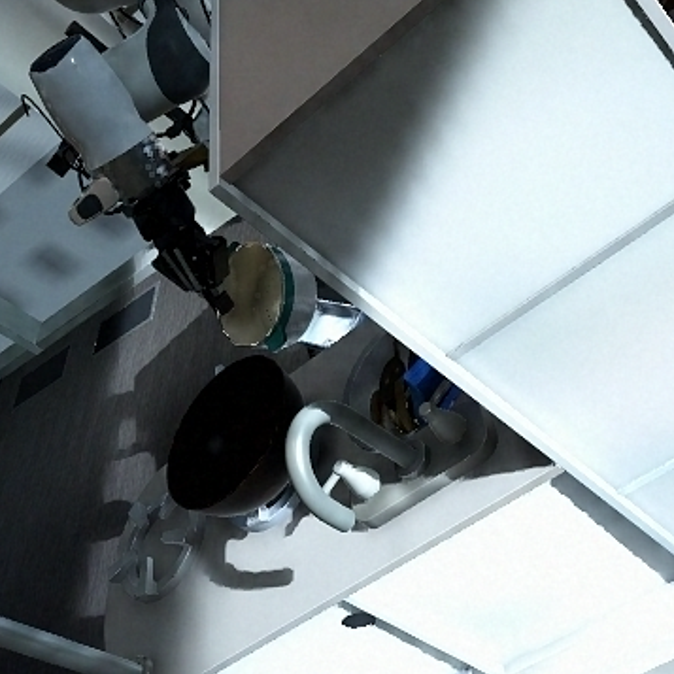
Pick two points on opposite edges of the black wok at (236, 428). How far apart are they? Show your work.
Real span ≈ 17.3 cm
Edges: (218, 515), (253, 355)
Apparent span = sqrt((253 - 218)^2 + (515 - 355)^2) = 164 px
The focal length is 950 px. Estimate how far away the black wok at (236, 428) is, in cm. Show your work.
Distance = focal length * real span / apparent span = 950 * 17.3 / 164 = 100.2 cm
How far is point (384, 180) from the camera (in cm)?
58.0
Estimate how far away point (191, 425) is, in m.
1.02
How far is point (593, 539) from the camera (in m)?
0.87
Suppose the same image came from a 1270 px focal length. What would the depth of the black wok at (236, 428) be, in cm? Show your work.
Distance = focal length * real span / apparent span = 1270 * 17.3 / 164 = 134.0 cm
